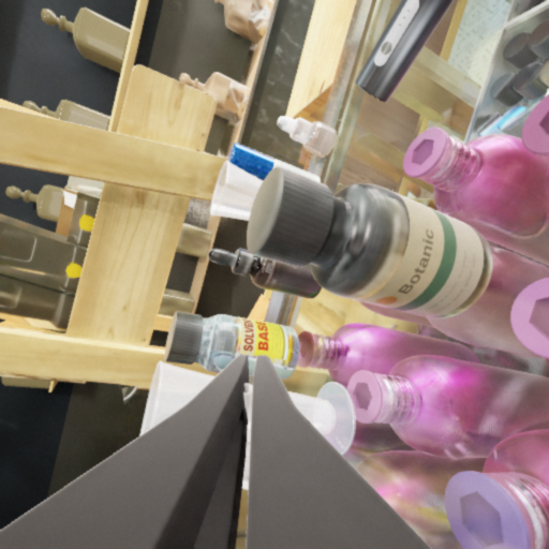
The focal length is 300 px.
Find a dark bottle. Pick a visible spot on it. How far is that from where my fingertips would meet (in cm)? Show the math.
Where the fingertips would meet: at (253, 373), depth ≈ 8.8 cm
Dark bottle: at (372, 247), depth ≈ 11.4 cm
Forward = object depth − fingertip depth = 11.4 − 8.8 = 2.6 cm
Right of the fingertips ≈ 4.3 cm
Down from the fingertips ≈ -3.9 cm
Distance = √(forward² + right² + down²) = √(2.6² + 4.3² + (-3.9)²) = 6.4 cm
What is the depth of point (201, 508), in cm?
3.8
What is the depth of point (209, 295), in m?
1.255
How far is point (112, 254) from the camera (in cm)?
38.8
